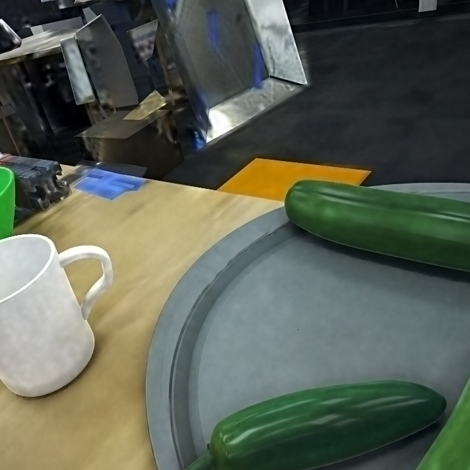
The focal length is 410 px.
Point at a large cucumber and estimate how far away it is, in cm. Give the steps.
Location: (424, 218)
Endpoints: (402, 257), (414, 193)
Apparent size = sqrt((414 - 402)^2 + (257 - 193)^2) = 65 px
True size ≈ 4.2 cm
Distance = focal length * true size / apparent size = 410 * 4.2 / 65 = 26.5 cm
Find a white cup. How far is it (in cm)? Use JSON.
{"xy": [10, 309], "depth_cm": 22.2}
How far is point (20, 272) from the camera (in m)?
0.287
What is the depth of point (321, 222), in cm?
29.8
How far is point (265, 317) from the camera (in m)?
0.274
